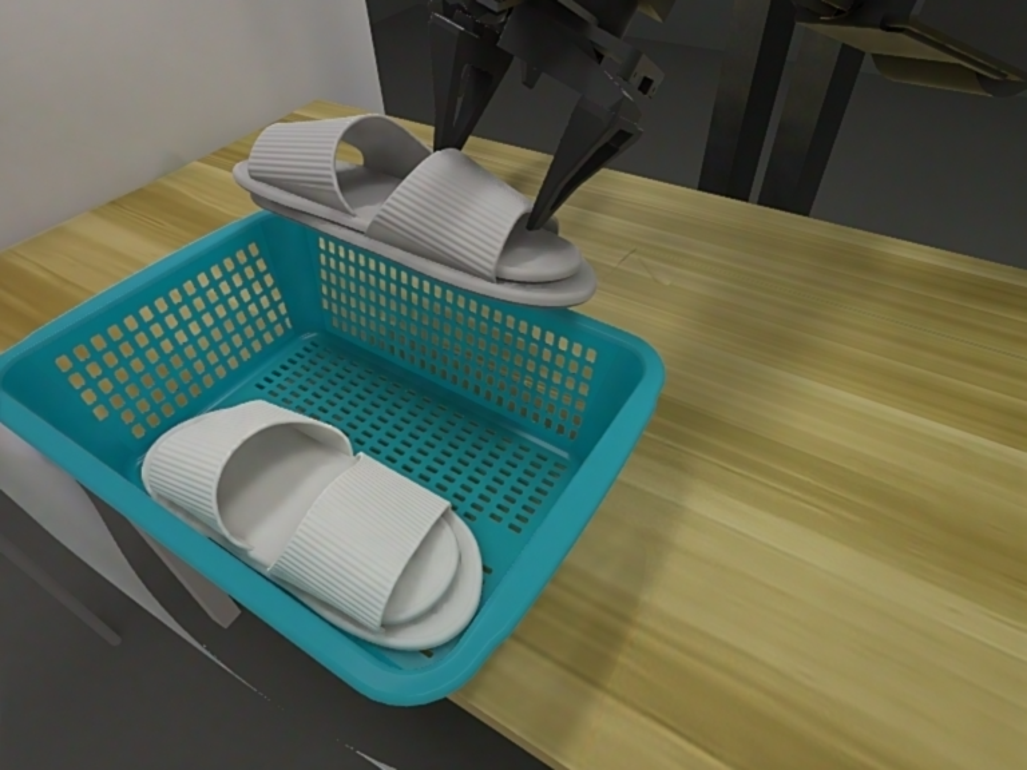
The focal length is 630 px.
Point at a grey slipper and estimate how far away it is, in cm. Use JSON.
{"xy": [423, 234], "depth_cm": 34.0}
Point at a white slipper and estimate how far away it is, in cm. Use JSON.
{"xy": [355, 508], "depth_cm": 35.7}
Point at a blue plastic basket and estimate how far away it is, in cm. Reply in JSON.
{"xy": [614, 415], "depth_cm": 40.4}
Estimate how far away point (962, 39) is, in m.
0.373
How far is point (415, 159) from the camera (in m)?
0.436
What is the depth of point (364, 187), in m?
0.420
